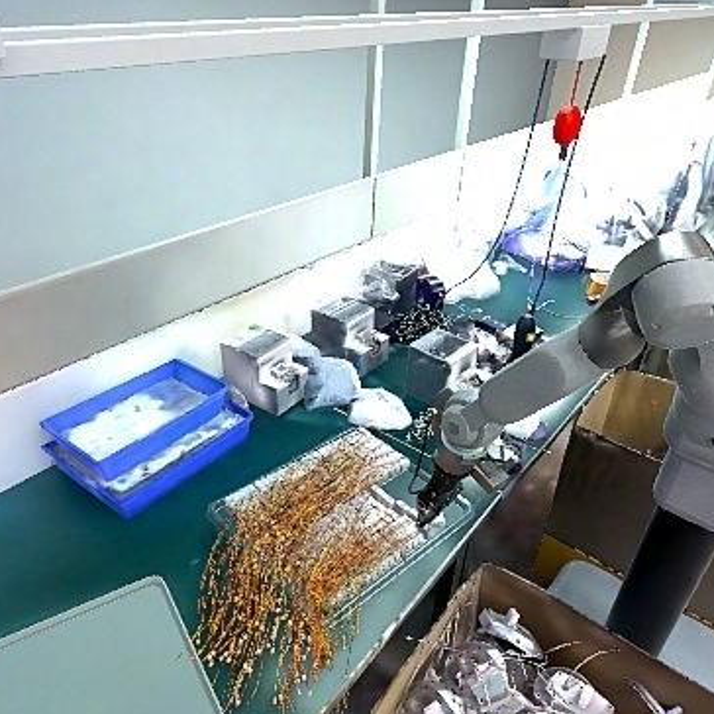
The range from the camera to the screw feeder at x=255, y=375 is 4.8 feet.
Comparing the blue plastic crate at x=177, y=405 with the point at x=477, y=305, the object at greater depth is the point at x=477, y=305.
The distance from the point at x=212, y=34 to the screw feeder at x=255, y=375 is 3.2 feet.
The z-distance from the camera to the point at x=328, y=242 is 5.8 feet.
The image puts the point at x=169, y=544 at a depth of 3.6 feet.
